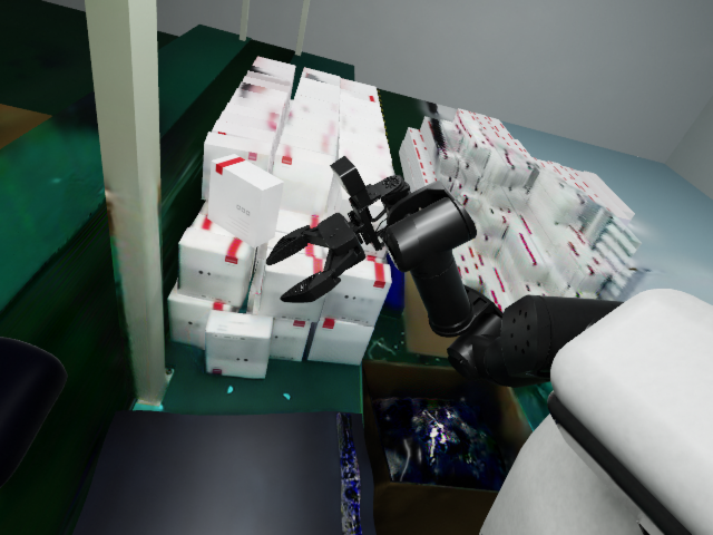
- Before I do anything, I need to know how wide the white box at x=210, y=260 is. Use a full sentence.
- The white box at x=210, y=260 measures 0.142 metres across.
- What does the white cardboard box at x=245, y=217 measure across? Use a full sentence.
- To fit around the white cardboard box at x=245, y=217, the fingers should spread 0.148 metres.
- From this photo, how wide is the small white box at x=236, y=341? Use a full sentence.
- The physical width of the small white box at x=236, y=341 comes out to 0.129 metres.
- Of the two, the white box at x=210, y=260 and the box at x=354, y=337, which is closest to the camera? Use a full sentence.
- Of the white box at x=210, y=260 and the box at x=354, y=337, the shallower in depth is the white box.
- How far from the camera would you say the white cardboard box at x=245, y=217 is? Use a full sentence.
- The white cardboard box at x=245, y=217 has a depth from the camera of 0.874 metres.
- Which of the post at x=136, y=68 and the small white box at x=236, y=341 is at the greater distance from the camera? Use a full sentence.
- Of the post at x=136, y=68 and the small white box at x=236, y=341, the one sitting further away is the small white box.
